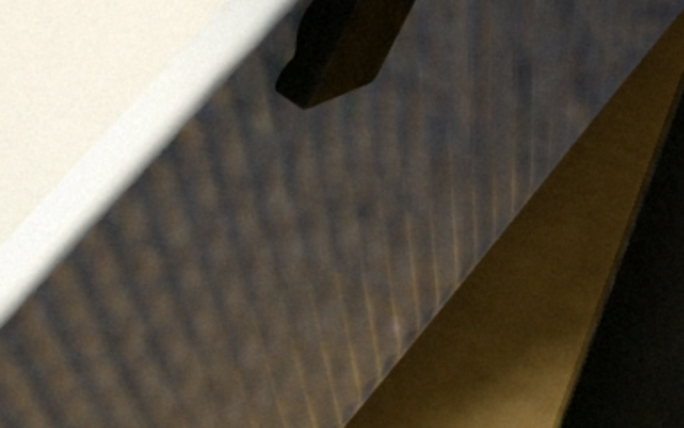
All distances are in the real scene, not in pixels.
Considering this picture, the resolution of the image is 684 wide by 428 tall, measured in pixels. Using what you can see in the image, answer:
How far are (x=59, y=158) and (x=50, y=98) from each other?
15mm

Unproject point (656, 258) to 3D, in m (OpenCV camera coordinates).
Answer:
(0.203, 0.028, 1.223)

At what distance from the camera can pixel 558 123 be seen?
0.38 m

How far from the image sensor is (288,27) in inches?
9.47

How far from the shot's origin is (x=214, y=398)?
0.30 m

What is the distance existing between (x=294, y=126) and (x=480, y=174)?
0.10 metres

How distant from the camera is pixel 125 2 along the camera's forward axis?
41.0 centimetres

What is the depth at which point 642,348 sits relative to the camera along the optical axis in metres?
1.20

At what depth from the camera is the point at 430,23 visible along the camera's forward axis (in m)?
0.28

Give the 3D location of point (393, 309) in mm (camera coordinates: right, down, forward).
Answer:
(10, 18, 348)

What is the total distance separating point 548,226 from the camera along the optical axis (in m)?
0.43

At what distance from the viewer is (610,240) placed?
429 millimetres

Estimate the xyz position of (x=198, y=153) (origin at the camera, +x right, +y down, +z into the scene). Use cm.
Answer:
(-1.9, -0.8, 24.0)

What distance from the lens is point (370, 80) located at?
0.26 meters

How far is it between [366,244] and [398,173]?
1.6 cm

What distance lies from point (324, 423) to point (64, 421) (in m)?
0.11
